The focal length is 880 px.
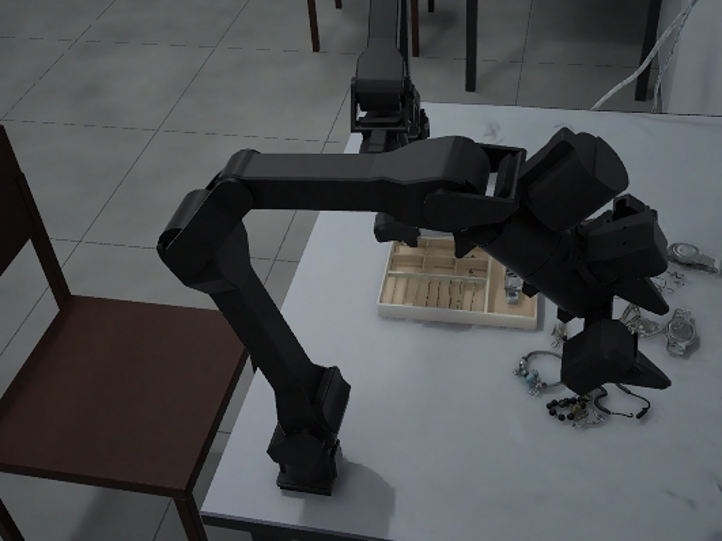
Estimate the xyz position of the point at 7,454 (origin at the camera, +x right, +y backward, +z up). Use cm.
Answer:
(-58.8, -148.2, -30.7)

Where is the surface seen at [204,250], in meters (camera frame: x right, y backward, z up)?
(-0.138, -0.779, 0.017)

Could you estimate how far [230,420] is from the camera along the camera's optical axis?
2.065m

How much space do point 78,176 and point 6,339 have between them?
2.381 feet

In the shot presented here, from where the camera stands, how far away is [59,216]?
2.701 m

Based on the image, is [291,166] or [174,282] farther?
[174,282]

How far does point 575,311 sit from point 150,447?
36.89 inches

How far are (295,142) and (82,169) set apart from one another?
2.302ft

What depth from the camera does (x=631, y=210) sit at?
2.373 ft

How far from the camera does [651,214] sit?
712 mm

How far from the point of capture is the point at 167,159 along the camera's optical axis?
2895 mm

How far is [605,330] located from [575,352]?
3.1cm

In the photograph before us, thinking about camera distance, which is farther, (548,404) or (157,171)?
(157,171)

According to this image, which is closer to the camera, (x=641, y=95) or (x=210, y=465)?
(x=210, y=465)

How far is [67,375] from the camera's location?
1605mm

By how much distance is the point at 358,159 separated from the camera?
735mm

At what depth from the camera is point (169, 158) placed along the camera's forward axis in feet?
9.514
